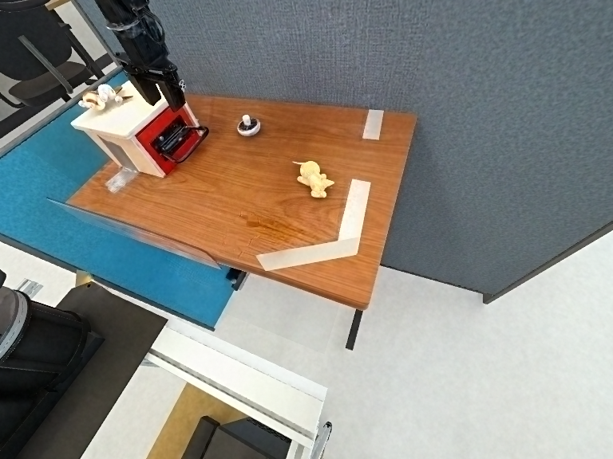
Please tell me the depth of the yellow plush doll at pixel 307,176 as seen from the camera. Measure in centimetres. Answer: 40.5
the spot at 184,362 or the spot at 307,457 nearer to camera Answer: spot at 307,457
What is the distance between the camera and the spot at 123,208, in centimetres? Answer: 45.0
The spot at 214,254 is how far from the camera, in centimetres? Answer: 36.9
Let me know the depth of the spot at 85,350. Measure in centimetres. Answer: 27.2
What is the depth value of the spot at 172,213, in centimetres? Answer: 42.7
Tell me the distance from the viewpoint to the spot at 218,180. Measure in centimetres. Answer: 45.6
